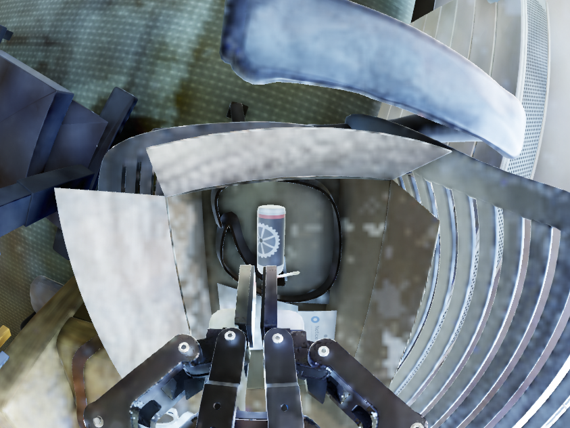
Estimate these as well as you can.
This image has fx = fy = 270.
<question>Along the line the hand is pointing, how far ahead of the fingertips does the black office chair at (326, 55) lie (cm)?</question>
<answer>About 3.2cm.</answer>
<question>What is the depth gap between the gripper fingertips and the black curved strap at (229, 221), along the approach direction only (cm)?</question>
<answer>About 19.4cm.</answer>
<question>Would the point at (207, 231) remain out ahead of the end effector after it moves 30cm forward? (yes/no)</question>
<answer>No.</answer>
<question>For the black office chair at (326, 55), what's the left/right correction for the gripper (cm)?</question>
<answer>Right: 3.2cm.</answer>
<question>How far sideways must you move the gripper to be aligned with the black curved strap at (229, 221) (cm)?</question>
<answer>Left: 4.9cm.</answer>
<question>How far from the tips of my gripper is the point at (330, 25) (cm)?</question>
<answer>About 13.4cm.</answer>
<question>Is the target, the point at (207, 231), left or right of where the fingers are?</question>
<answer>Left.</answer>
